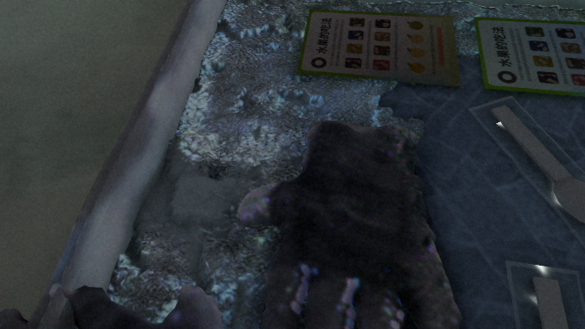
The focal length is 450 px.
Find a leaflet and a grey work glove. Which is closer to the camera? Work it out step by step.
Leaflet: pixel (527, 50), depth ≈ 36.5 cm
Grey work glove: pixel (357, 244), depth ≈ 25.4 cm
Comparison: 25.4 < 36.5
Answer: grey work glove
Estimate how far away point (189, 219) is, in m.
0.309
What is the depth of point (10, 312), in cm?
25.1
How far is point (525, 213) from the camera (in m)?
0.279
